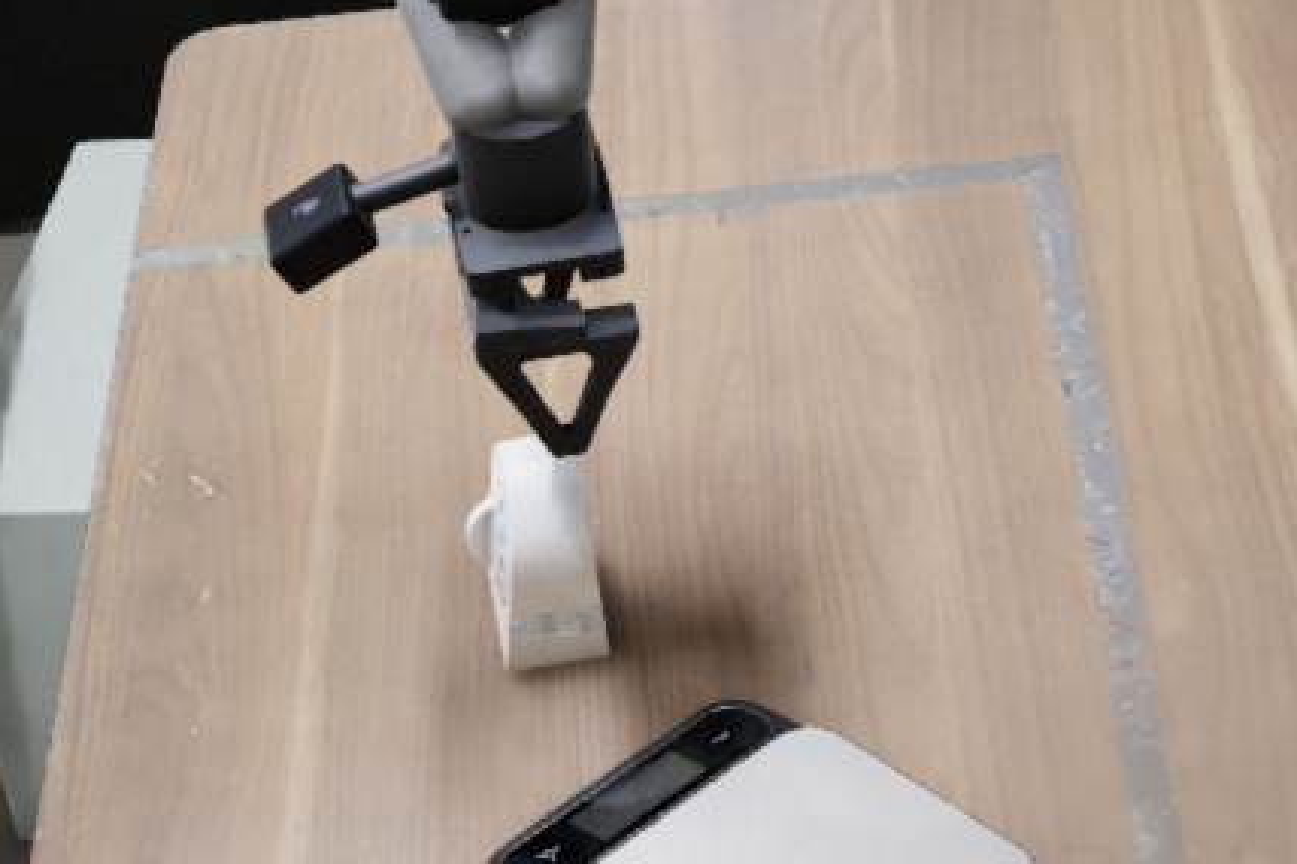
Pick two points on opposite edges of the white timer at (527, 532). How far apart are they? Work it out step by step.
True size ≈ 9.9 cm
Opposite edges: (510, 439), (551, 663)
Size in the image = √((551 - 510)² + (663 - 439)²) = 228 px
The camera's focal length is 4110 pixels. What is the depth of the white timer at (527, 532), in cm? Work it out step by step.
Depth = focal length × true size / size in the image = 4110 × 9.9 / 228 = 178.5 cm
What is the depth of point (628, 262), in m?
2.03
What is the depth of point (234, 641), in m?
1.83
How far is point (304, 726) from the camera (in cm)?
177.4
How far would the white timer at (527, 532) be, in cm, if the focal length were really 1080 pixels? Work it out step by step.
Depth = focal length × true size / size in the image = 1080 × 9.9 / 228 = 46.9 cm
